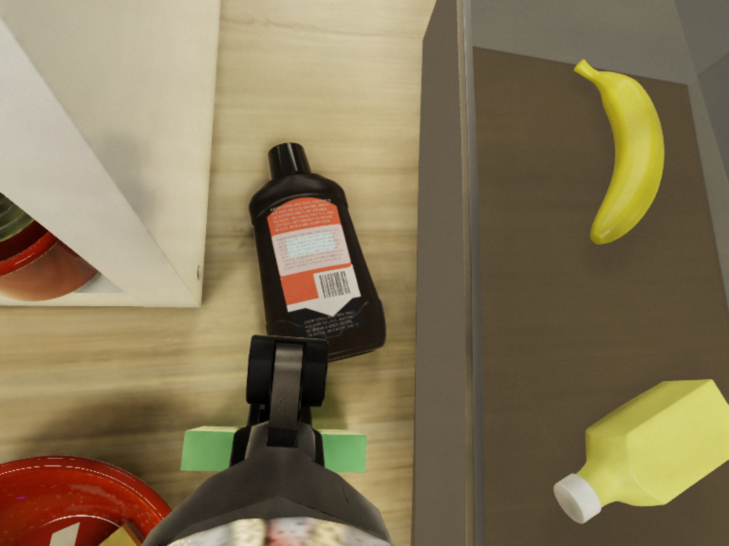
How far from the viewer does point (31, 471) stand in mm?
244

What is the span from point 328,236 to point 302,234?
0.060 ft

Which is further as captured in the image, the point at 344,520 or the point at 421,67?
the point at 421,67

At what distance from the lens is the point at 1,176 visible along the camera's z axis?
143 millimetres

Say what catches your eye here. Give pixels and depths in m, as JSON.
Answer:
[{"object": "yellow bottle", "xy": [632, 456], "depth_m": 0.310}]

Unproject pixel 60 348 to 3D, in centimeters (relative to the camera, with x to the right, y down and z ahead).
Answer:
(-19.5, 4.8, 31.0)

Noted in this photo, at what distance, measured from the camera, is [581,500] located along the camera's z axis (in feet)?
1.001

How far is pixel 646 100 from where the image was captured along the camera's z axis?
1.340 ft

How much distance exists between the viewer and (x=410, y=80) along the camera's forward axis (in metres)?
0.417

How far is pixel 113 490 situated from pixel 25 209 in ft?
0.604

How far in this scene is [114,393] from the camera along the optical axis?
0.308 meters

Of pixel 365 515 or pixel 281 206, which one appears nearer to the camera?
pixel 365 515

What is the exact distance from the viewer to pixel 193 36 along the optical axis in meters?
0.278

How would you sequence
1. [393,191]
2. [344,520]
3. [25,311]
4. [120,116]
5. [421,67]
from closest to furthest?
1. [344,520]
2. [120,116]
3. [25,311]
4. [393,191]
5. [421,67]

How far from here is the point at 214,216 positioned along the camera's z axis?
352 mm

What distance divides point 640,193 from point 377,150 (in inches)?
8.33

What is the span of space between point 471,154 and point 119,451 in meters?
0.278

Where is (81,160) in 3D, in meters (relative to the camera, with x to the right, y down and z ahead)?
(-0.080, -0.032, 0.136)
